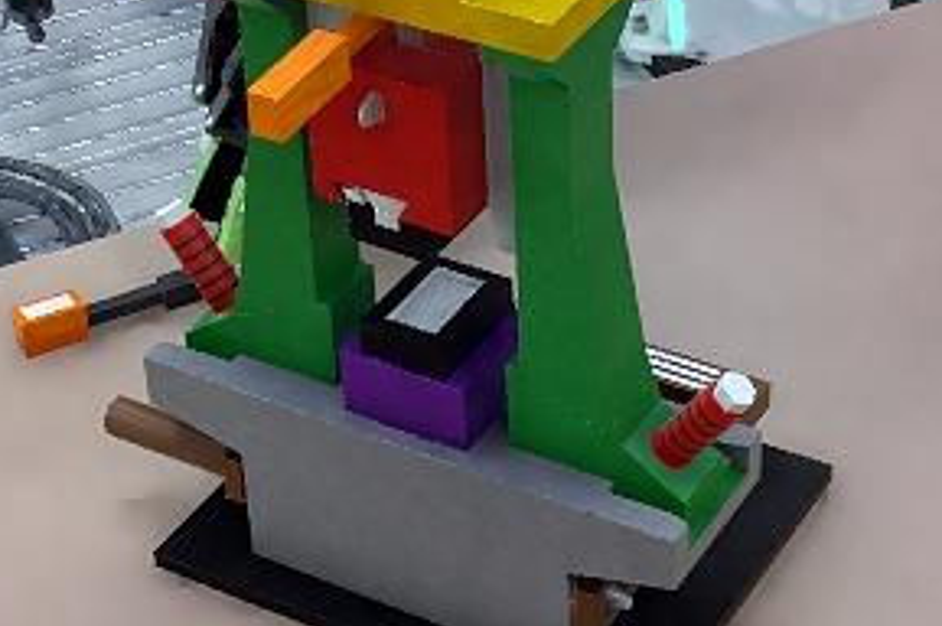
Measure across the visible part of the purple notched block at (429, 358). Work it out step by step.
True span ≈ 6.5 cm
Opposite edges: (405, 432), (461, 264)
Span in pixels = √((461 − 405)² + (432 − 264)²) = 177 px
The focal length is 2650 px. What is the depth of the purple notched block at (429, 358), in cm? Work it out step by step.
Distance from the camera = focal length × true span / span in pixels = 2650 × 6.5 / 177 = 97.3 cm
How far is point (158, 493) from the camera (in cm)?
107.6
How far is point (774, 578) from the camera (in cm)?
101.2
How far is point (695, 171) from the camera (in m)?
1.245
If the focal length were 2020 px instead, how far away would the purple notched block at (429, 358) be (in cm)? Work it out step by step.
Distance from the camera = focal length × true span / span in pixels = 2020 × 6.5 / 177 = 74.2 cm
